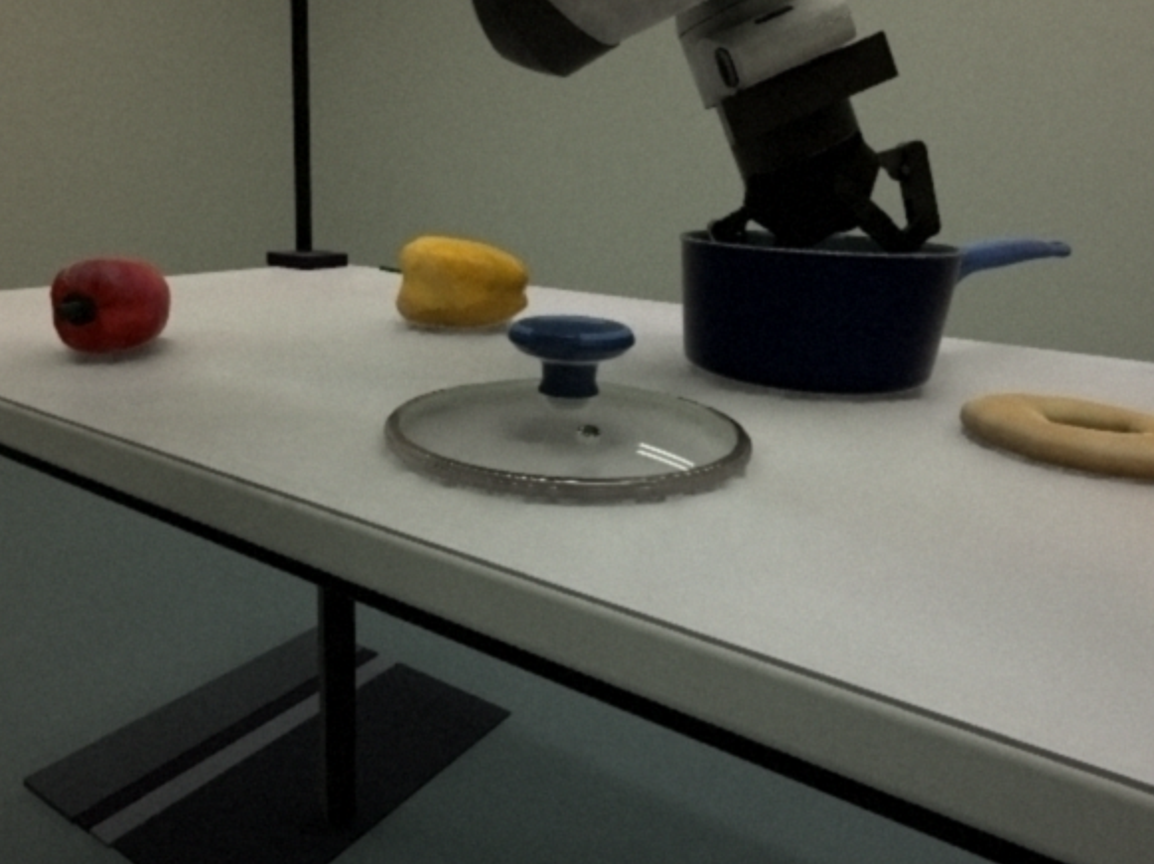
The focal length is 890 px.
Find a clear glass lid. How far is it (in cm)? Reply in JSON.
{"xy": [527, 432], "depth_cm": 37.5}
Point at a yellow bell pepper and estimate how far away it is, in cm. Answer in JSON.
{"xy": [430, 294], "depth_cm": 67.4}
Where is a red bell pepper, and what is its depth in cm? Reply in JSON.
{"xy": [92, 306], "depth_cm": 53.6}
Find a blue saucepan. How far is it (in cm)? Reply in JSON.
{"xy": [805, 318], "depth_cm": 50.2}
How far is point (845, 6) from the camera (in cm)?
46.0
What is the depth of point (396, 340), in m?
0.645
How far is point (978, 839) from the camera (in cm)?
26.9
